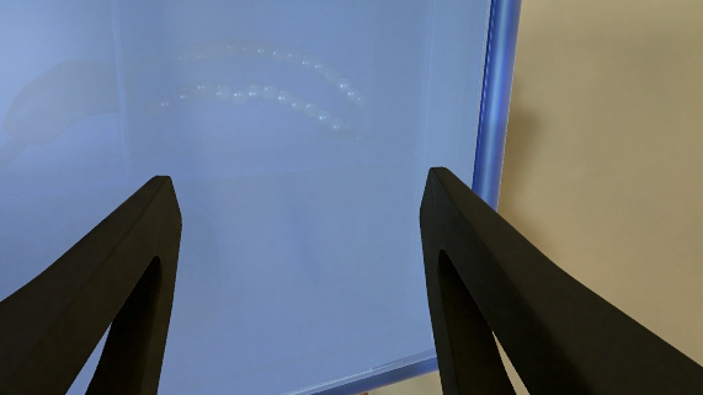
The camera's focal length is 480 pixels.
The distance from the fingertips to the spot at pixel 491,80 is 63 mm.
